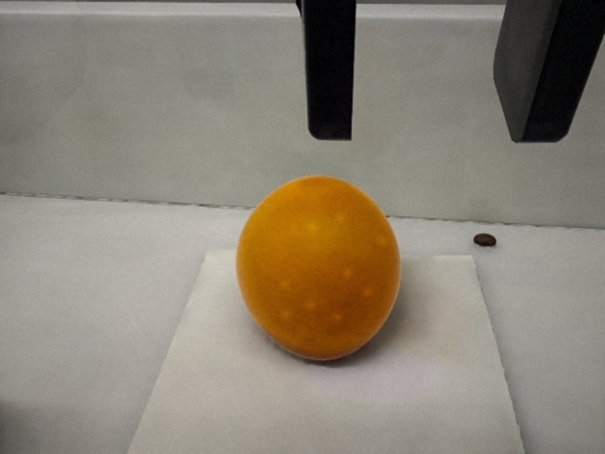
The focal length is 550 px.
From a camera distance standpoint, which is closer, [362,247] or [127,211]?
[362,247]

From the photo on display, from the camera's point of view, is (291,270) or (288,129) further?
(288,129)

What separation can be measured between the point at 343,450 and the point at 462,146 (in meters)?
0.150

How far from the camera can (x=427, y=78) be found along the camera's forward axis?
0.800ft

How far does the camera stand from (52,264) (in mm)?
265

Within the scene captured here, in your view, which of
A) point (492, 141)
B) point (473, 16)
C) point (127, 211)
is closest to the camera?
point (473, 16)

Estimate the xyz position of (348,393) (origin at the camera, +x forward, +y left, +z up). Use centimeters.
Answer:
(19.4, -1.6, -5.8)

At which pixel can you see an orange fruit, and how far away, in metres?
(298, 280), 0.185 metres

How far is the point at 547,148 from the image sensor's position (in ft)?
0.829

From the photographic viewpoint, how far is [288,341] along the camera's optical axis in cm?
19.8

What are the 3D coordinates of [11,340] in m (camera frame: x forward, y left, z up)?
(0.224, 0.118, -0.046)

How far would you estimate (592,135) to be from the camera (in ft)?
0.806

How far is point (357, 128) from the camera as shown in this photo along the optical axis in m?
0.262

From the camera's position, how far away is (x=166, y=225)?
0.289 meters

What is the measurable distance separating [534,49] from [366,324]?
0.136 metres

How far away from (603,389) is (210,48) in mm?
210

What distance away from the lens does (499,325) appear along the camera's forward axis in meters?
0.222

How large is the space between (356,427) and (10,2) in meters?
0.256
